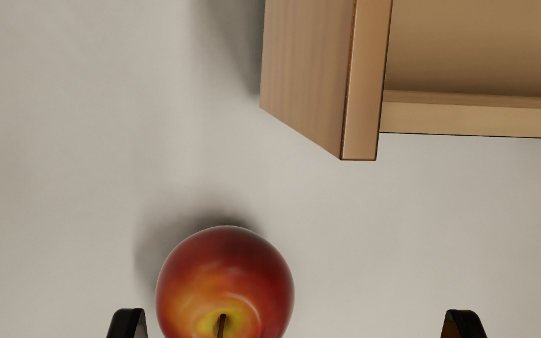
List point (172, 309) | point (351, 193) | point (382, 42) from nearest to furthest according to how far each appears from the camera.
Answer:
point (382, 42) < point (172, 309) < point (351, 193)

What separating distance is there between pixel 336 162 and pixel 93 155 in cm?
15.6

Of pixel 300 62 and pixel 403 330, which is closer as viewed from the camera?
pixel 300 62

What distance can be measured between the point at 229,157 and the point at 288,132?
0.135 ft

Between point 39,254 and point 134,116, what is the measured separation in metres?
0.11

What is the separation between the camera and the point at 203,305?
306mm

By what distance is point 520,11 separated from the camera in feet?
1.02

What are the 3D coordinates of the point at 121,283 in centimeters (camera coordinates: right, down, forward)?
(-9.7, 7.5, 37.2)

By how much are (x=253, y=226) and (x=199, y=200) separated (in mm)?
40

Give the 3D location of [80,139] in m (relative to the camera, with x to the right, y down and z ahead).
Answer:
(-0.115, -0.018, 0.347)

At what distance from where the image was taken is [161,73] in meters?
0.35

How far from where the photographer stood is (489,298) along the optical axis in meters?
0.43

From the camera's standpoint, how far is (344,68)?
0.20 m

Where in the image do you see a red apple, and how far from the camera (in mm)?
(227,313), 320 mm

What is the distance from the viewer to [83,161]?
1.149 ft

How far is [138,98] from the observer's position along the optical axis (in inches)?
13.69

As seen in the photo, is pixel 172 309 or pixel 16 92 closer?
pixel 172 309

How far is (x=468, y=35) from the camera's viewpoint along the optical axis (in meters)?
0.31
